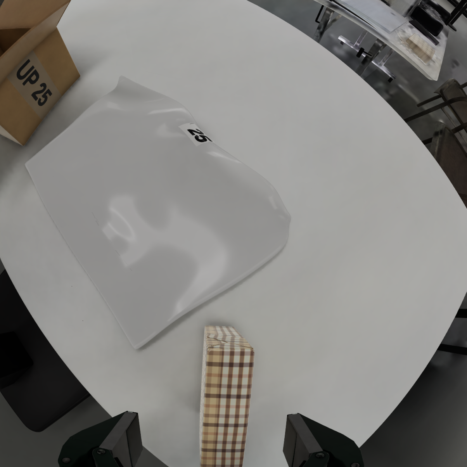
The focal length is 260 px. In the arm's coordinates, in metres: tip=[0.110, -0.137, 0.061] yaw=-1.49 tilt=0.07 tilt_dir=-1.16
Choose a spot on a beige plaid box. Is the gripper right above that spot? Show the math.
Beige plaid box: pixel (221, 373)
Where the gripper would land: (210, 413)
Gap right in the image ≈ 0.007 m
Gap up in the image ≈ 0.028 m
Image right, in the arm's axes = (cos(yaw), sin(yaw)) = (cos(-1.49), sin(-1.49)) = (0.081, -0.997)
Image up, in the arm's axes = (-sin(yaw), cos(yaw)) = (0.997, 0.081)
Move = gap right × image right + gap up × image up = 0.007 × (0.081, -0.997) + 0.028 × (0.997, 0.081) = (0.028, -0.005) m
New position = tip + move = (0.110, -0.137) + (0.028, -0.005) = (0.138, -0.142) m
Distance to move = √(0.028² + (-0.005)²) = 0.028 m
Lined up (within 0.02 m)? 0.028 ≥ 0.02, so no
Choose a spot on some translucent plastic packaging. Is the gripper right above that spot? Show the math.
Translucent plastic packaging: pixel (117, 208)
Where the gripper would land: (210, 413)
Gap right in the image ≈ -0.094 m
Gap up in the image ≈ 0.162 m
Image right, in the arm's axes = (cos(yaw), sin(yaw)) = (cos(-1.49), sin(-1.49)) = (0.081, -0.997)
Image up, in the arm's axes = (-sin(yaw), cos(yaw)) = (0.997, 0.081)
Move = gap right × image right + gap up × image up = -0.094 × (0.081, -0.997) + 0.162 × (0.997, 0.081) = (0.154, 0.107) m
New position = tip + move = (0.110, -0.137) + (0.154, 0.107) = (0.264, -0.030) m
Distance to move = √(0.154² + 0.107²) = 0.188 m
Lined up (within 0.02 m)? 0.188 ≥ 0.02, so no
